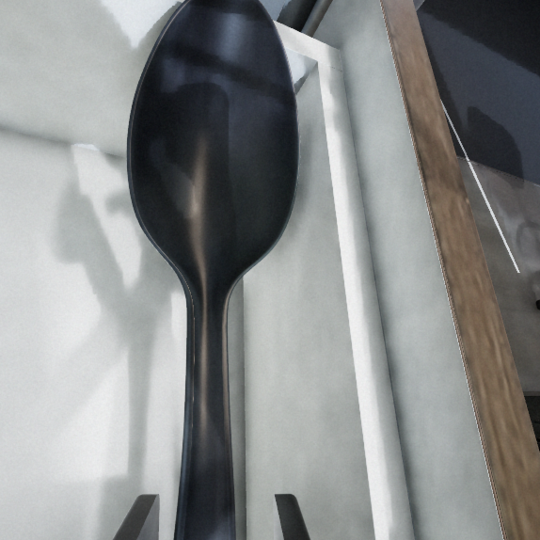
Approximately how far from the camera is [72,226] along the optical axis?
0.467ft

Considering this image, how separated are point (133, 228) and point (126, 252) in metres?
0.01

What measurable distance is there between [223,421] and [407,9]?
16.8cm

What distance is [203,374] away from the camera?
0.10 meters

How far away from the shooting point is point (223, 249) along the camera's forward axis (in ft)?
0.40

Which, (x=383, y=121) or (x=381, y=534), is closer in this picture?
(x=381, y=534)

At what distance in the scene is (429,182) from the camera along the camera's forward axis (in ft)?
0.31

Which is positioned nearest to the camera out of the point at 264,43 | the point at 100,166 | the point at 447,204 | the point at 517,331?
the point at 447,204

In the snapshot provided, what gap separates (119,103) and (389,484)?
0.18 metres

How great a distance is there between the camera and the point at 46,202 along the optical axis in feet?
0.46

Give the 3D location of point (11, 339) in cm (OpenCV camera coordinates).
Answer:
(-11.2, 3.0, 11.4)

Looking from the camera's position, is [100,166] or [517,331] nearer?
[100,166]

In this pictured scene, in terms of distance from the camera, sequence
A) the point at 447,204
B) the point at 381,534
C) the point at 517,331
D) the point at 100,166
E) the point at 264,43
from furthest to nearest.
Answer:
the point at 517,331 > the point at 100,166 > the point at 264,43 > the point at 447,204 > the point at 381,534

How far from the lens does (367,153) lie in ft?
0.38

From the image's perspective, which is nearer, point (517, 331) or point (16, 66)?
point (16, 66)

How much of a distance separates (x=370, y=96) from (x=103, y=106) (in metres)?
0.12

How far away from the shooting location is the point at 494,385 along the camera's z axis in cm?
7.6

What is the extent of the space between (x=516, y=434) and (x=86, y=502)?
5.82 inches

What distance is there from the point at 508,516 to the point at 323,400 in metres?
0.05

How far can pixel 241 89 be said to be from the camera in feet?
0.40

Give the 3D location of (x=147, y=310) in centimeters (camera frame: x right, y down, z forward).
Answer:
(-6.4, 2.1, 14.5)

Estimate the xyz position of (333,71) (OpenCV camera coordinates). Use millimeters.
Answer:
(25, -82, 134)

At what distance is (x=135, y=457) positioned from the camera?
120 mm
